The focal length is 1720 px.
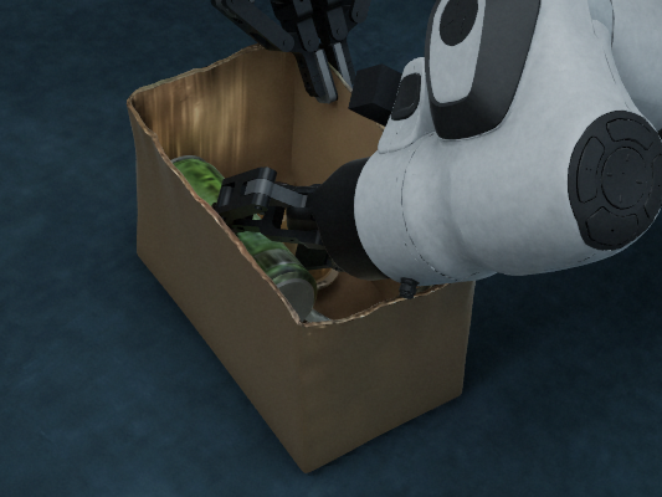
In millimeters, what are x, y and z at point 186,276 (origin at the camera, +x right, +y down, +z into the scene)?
(-99, 19, 1182)

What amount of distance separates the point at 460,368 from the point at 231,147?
0.232 metres

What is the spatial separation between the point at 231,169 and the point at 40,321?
0.175 metres

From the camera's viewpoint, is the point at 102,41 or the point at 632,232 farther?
the point at 102,41

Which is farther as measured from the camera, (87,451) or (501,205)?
(87,451)

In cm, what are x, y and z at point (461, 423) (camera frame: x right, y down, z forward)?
(8.9, 11.9, 117.1)

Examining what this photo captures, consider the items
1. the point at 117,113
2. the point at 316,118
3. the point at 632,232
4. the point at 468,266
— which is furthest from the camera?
the point at 117,113

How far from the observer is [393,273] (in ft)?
3.271

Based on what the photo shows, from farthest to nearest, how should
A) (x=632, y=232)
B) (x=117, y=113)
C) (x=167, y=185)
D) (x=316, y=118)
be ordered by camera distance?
(x=117, y=113), (x=316, y=118), (x=167, y=185), (x=632, y=232)

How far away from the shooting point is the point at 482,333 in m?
1.224

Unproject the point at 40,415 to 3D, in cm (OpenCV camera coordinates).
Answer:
(-19.5, 11.2, 115.8)

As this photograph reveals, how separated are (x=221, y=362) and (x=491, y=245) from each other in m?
0.330

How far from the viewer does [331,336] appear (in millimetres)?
1035

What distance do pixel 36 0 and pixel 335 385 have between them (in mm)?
525

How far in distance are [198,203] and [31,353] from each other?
193 millimetres

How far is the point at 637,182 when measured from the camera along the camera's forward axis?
883 mm

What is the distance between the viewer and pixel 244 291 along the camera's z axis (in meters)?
1.085

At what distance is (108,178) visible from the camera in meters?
1.307

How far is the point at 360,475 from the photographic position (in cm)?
113.9

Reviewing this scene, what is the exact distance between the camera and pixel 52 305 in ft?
4.010

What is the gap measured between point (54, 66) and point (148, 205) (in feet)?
0.797

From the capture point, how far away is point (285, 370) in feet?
3.534

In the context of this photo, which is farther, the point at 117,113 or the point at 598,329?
the point at 117,113
